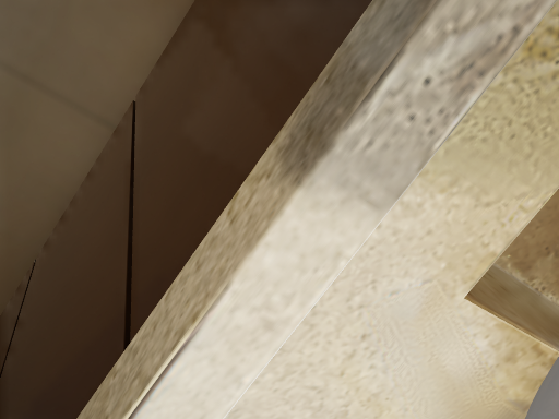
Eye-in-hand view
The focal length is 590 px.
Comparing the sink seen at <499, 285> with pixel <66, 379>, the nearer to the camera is the sink seen at <499, 285>.
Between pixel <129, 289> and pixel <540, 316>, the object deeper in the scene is pixel <129, 289>.
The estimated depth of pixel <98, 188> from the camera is 101 cm.
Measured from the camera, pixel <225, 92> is 62 cm away.
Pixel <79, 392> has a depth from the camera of 55 cm.
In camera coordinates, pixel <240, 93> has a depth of 57 cm.
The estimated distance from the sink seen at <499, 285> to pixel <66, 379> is 43 cm.
